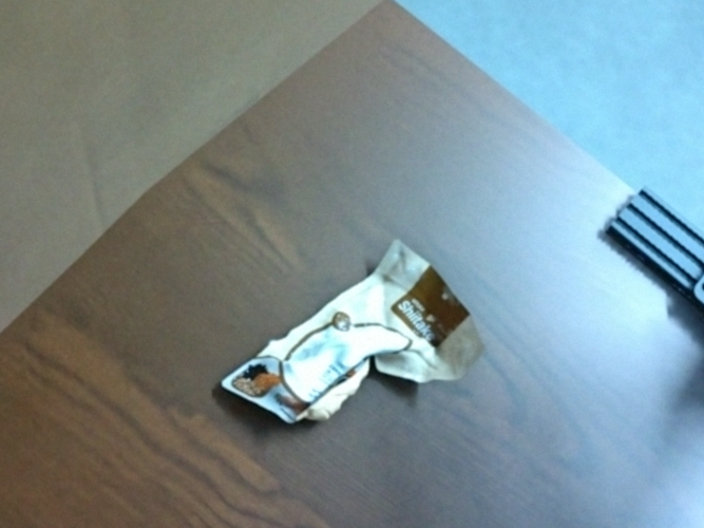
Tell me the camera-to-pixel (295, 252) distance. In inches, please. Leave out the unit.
44.1
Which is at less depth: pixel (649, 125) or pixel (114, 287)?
pixel (114, 287)
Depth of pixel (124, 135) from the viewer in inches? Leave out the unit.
38.6
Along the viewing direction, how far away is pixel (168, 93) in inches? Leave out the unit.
38.9
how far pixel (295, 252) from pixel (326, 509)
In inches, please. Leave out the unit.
9.5
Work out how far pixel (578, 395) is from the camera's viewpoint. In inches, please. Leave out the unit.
43.5
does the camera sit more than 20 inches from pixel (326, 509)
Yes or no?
Yes.
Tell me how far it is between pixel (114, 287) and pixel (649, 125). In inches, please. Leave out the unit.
50.1
